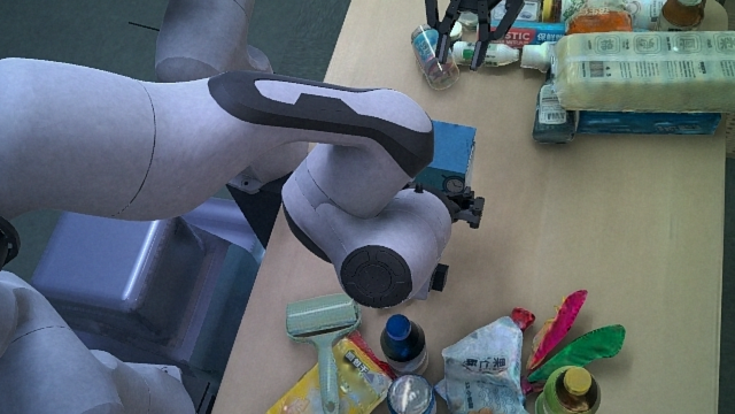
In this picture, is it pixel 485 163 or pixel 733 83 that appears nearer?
pixel 733 83

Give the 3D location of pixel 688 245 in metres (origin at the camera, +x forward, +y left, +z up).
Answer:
(1.080, -0.487, -0.058)

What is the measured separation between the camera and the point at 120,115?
1.642ft

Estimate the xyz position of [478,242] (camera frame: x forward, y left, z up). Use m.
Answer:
(1.127, -0.176, -0.056)

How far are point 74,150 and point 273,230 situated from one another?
71.2 centimetres

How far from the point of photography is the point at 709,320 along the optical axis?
1.023m

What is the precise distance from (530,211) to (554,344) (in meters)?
0.232

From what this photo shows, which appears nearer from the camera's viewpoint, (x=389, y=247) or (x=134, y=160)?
(x=134, y=160)

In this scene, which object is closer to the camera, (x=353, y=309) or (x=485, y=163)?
(x=353, y=309)

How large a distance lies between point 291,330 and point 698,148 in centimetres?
71.4

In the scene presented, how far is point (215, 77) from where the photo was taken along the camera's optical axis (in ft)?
1.883

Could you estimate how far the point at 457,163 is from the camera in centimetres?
94.1

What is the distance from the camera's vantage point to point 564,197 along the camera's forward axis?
3.756 feet

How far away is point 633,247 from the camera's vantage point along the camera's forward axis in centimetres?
109.0

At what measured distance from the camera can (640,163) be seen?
3.790ft

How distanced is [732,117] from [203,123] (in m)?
1.560

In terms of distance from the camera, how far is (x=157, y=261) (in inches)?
46.26
